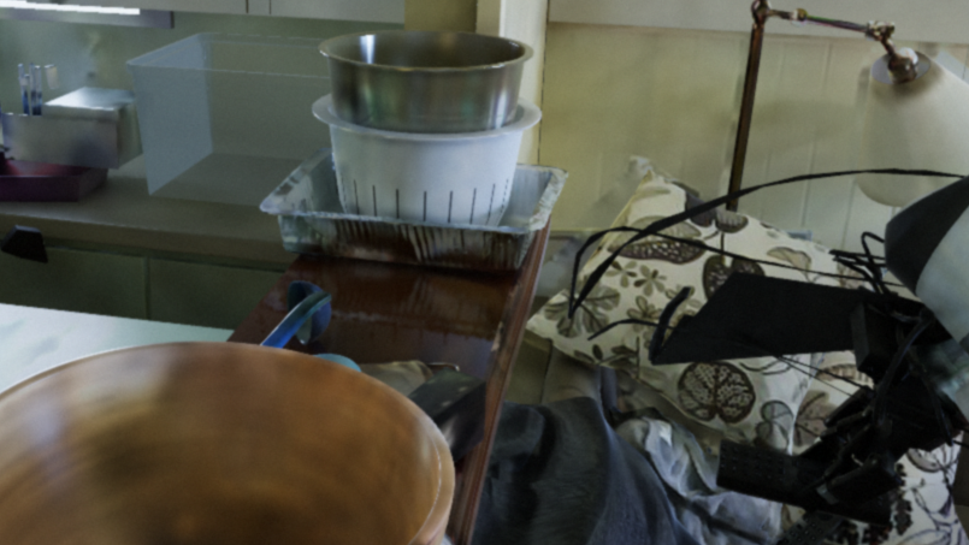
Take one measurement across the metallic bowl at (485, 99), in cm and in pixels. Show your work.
Actual size ≈ 21.1 cm
Opposite edges: (329, 81), (521, 81)
Apparent size = 521 − 329 = 192 px
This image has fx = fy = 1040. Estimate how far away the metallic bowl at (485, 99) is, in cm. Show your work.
Distance = focal length × actual size ÷ apparent size = 1040 × 21.1 ÷ 192 = 114.3 cm
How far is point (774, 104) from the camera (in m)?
2.023
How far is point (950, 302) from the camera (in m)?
0.846
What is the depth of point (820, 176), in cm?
102.1
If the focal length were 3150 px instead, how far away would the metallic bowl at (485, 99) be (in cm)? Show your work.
Distance = focal length × actual size ÷ apparent size = 3150 × 21.1 ÷ 192 = 346.2 cm
